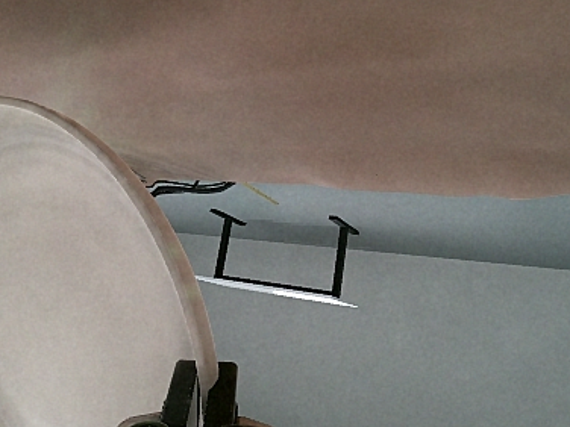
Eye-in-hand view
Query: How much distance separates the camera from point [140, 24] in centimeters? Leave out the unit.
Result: 36.8
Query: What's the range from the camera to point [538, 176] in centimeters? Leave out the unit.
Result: 58.2
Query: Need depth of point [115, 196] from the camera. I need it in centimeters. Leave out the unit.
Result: 17.3
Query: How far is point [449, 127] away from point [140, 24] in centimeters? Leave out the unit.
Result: 29.9
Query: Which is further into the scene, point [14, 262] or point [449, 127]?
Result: point [449, 127]
